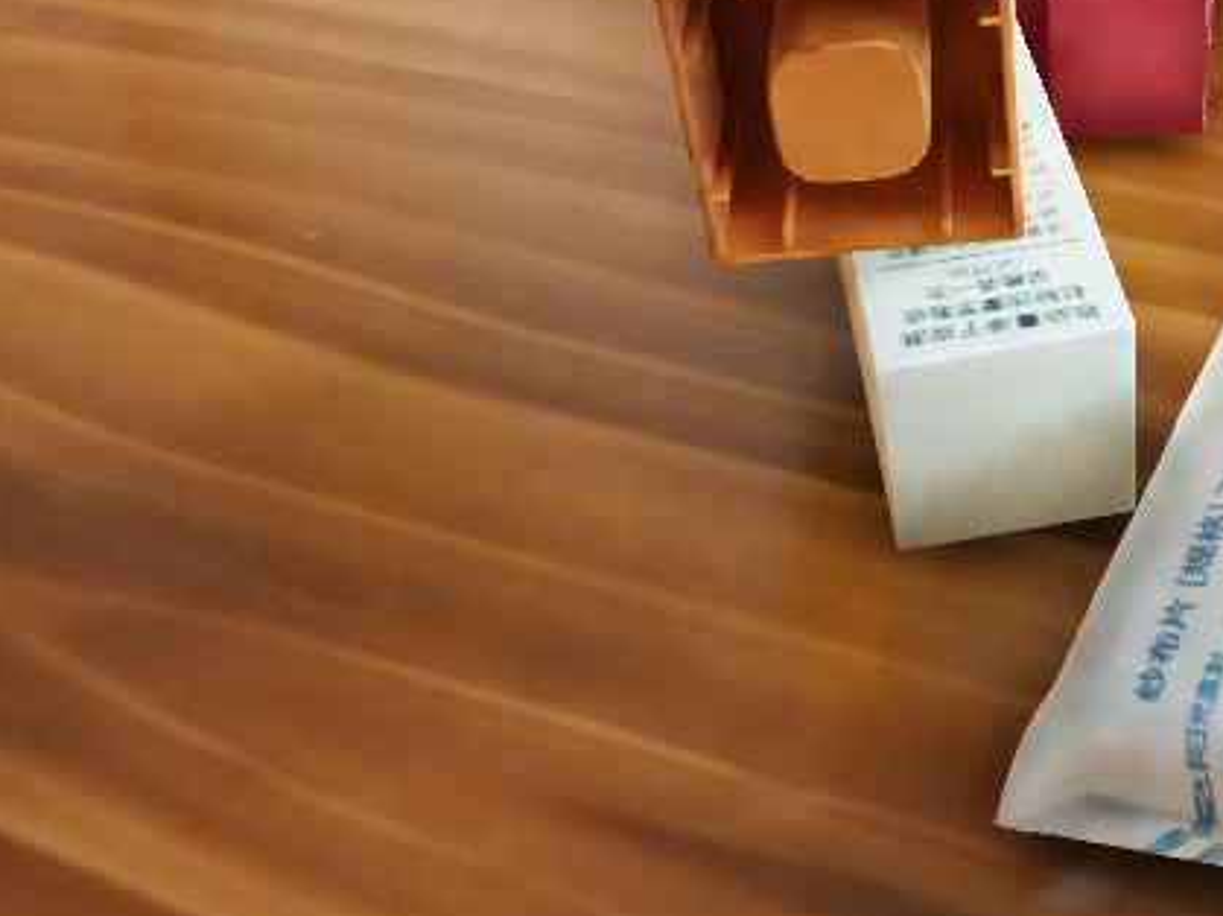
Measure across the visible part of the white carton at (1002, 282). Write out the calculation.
Physical size: about 2.8 cm
Edge pixels: (849, 314), (1111, 260)
Apparent size = sqrt((1111 - 849)^2 + (314 - 260)^2) = 268 px
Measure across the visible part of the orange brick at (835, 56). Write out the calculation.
Physical size: about 3.2 cm
Edge pixels: (671, 71), (1015, 41)
Apparent size = sqrt((1015 - 671)^2 + (71 - 41)^2) = 345 px
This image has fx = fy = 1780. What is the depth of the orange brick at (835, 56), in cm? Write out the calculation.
Depth = focal length * physical size / apparent size = 1780 * 3.2 / 345 = 16.5 cm
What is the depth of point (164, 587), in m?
0.196
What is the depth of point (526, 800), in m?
0.168
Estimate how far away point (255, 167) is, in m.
0.255
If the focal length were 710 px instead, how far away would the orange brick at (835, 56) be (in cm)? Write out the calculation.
Depth = focal length * physical size / apparent size = 710 * 3.2 / 345 = 6.6 cm
